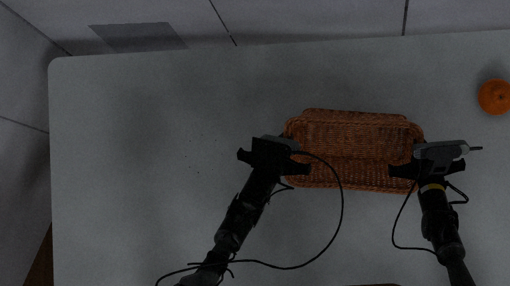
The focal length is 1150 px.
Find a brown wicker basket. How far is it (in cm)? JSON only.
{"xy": [324, 115], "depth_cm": 247.4}
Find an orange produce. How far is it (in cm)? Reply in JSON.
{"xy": [494, 92], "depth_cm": 254.4}
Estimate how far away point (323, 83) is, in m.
2.631
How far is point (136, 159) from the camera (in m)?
2.624
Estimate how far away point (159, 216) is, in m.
2.612
